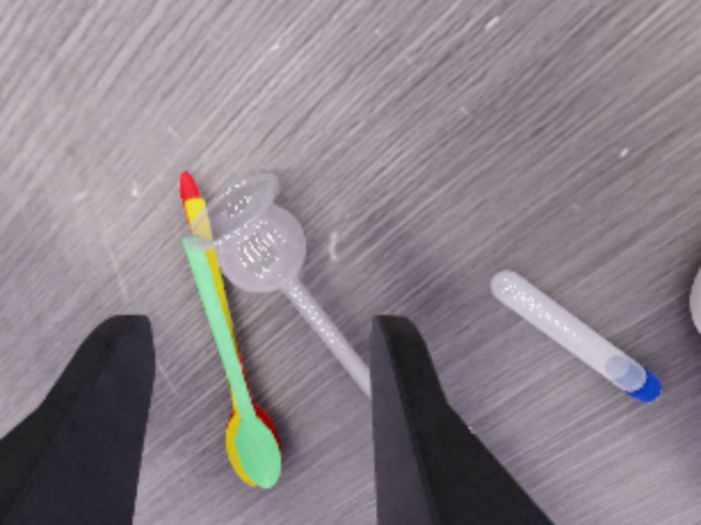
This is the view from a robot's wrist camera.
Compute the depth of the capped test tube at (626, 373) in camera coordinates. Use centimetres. roughly 21.5 cm
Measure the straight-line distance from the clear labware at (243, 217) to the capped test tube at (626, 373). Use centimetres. roughly 15.9 cm
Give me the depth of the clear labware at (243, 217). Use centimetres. roughly 17.7 cm
